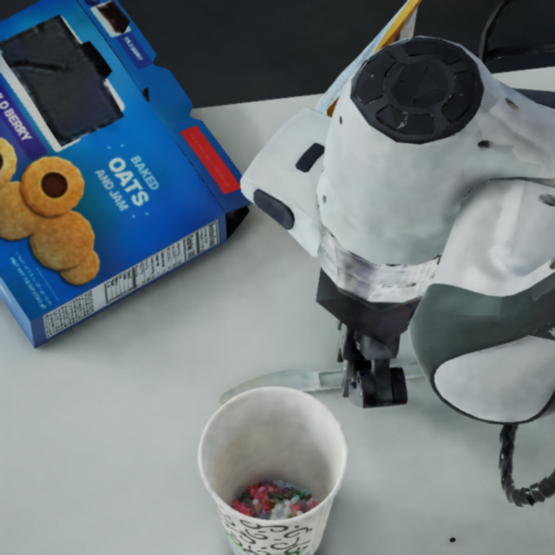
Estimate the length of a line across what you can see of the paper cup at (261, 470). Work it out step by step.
Real size ≈ 8.6 cm
Edges: (199, 470), (346, 470)
Size in the image = 346 - 199 = 147 px
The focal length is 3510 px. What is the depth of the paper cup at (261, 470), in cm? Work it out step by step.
Distance from the camera = focal length × real size / size in the image = 3510 × 8.6 / 147 = 205.3 cm
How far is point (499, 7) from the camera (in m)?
2.124
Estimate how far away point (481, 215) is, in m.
1.912
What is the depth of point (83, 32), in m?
2.276
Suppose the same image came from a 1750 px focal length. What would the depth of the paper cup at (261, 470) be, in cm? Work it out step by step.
Distance from the camera = focal length × real size / size in the image = 1750 × 8.6 / 147 = 102.4 cm
